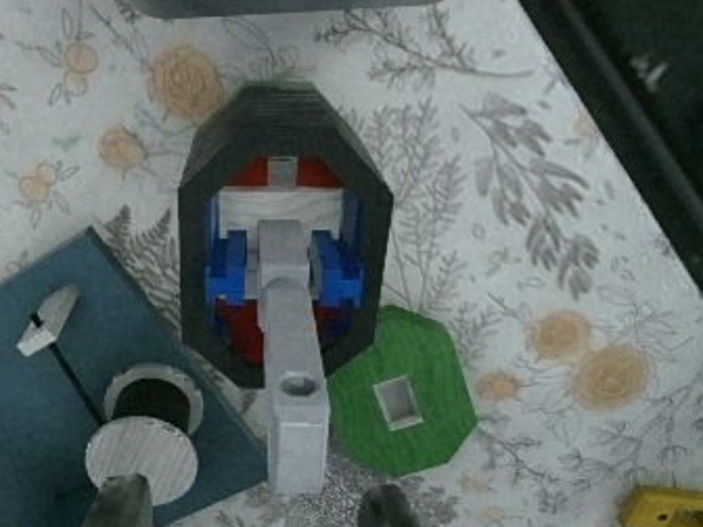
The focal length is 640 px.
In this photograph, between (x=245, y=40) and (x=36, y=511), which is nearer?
(x=245, y=40)

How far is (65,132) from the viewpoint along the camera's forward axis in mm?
257

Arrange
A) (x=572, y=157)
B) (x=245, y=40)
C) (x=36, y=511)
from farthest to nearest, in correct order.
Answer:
1. (x=36, y=511)
2. (x=572, y=157)
3. (x=245, y=40)

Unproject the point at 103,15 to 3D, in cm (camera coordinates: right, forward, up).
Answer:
(-9.7, 24.1, 9.7)

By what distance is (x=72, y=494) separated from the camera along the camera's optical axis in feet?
1.044

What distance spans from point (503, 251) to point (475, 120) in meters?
0.064

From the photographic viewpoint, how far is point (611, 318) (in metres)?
0.335

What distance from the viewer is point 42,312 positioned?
25.8cm

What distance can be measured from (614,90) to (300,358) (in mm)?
215

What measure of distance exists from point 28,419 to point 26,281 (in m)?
0.081

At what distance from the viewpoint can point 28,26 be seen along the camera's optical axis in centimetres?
23.8

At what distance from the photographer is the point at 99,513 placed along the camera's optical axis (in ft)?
0.335

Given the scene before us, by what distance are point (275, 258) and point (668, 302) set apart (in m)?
0.223

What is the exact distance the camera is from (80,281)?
273mm

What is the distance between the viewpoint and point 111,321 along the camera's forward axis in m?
0.284

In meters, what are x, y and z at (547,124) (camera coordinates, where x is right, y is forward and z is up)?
(0.078, 0.288, 0.057)

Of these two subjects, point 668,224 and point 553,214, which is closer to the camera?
point 553,214
